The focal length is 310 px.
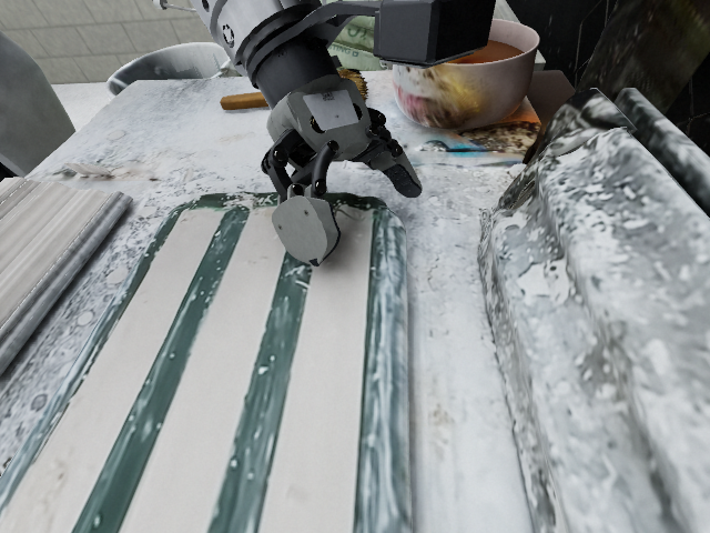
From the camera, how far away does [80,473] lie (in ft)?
0.56

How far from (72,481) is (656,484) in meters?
0.27

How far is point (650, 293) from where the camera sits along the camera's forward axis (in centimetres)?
12.9

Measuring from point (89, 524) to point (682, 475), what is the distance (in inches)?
9.88

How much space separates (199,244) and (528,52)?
39.0 cm

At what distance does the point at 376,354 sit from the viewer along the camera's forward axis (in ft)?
0.65

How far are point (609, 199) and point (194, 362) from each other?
0.844 ft

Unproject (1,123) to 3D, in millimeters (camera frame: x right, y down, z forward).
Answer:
(-531, -214, 467)

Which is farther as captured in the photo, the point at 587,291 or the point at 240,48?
the point at 240,48

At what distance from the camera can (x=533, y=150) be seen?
1.217 feet

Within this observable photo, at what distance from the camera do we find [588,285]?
14.6 cm

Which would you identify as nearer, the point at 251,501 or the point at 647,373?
the point at 647,373

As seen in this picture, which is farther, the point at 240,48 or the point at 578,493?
the point at 240,48

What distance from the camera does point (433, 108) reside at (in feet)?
1.20

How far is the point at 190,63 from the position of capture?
1.44 m

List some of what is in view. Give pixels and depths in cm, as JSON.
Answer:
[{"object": "wide bristle brush", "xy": [259, 102], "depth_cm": 45.1}]

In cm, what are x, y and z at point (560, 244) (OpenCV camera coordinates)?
(11.4, -1.2, 17.3)

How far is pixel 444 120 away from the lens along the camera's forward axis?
37.1 cm
